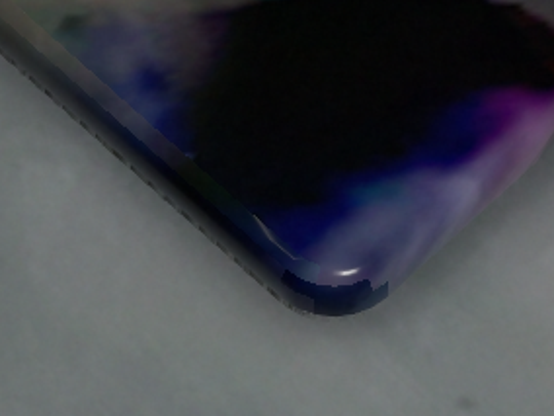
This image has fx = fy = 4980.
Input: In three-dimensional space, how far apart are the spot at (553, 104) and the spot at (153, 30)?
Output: 49 millimetres
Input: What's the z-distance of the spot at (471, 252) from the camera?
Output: 594 millimetres
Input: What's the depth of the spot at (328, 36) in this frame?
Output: 598 millimetres
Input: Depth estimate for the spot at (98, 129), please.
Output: 598 millimetres
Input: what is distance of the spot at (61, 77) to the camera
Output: 598 millimetres
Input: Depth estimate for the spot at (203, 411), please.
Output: 585 millimetres
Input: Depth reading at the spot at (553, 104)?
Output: 593 millimetres
